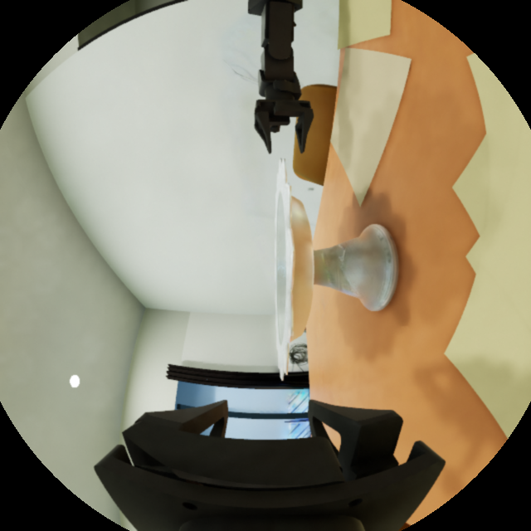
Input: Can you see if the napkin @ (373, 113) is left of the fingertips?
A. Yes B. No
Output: B
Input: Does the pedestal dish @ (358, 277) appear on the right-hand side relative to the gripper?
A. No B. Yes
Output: B
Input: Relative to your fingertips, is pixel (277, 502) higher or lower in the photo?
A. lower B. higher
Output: A
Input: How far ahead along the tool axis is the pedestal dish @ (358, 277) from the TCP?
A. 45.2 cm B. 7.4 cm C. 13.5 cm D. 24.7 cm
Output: C
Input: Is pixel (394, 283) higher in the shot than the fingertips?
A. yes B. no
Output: A
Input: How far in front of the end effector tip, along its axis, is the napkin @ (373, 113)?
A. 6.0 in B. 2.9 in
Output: B
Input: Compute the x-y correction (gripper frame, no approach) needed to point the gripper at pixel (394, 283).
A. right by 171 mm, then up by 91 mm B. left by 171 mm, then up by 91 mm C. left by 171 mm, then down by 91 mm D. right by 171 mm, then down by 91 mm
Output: A
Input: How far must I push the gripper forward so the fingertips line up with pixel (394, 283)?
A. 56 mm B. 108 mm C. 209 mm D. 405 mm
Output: B
